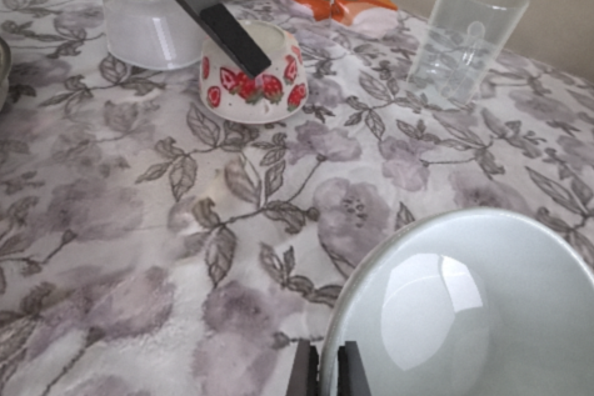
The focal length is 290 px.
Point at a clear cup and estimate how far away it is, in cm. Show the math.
Position in the image: (448, 59)
Edges: (428, 20), (493, 60)
Apparent span = sqrt((493 - 428)^2 + (60 - 20)^2) = 76 px
True span ≈ 7.7 cm
Depth = focal length * true span / apparent span = 290 * 7.7 / 76 = 29.4 cm
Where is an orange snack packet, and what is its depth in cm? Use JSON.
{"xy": [380, 14], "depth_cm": 43.9}
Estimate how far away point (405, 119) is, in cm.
31.9
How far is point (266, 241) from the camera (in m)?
0.212
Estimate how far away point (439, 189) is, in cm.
26.2
